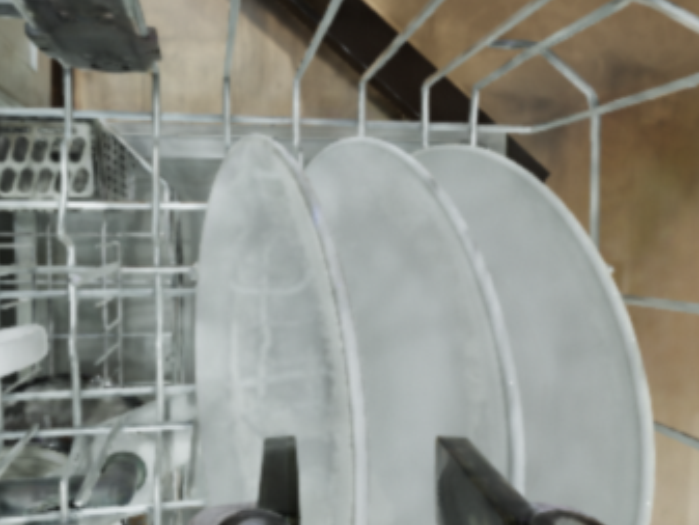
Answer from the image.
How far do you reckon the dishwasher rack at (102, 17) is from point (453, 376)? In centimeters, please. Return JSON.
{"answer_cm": 20.3}

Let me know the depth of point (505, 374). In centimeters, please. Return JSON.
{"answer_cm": 13.2}

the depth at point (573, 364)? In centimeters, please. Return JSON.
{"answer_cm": 17.2}

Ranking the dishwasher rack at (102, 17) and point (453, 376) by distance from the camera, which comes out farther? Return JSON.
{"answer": "dishwasher rack at (102, 17)"}

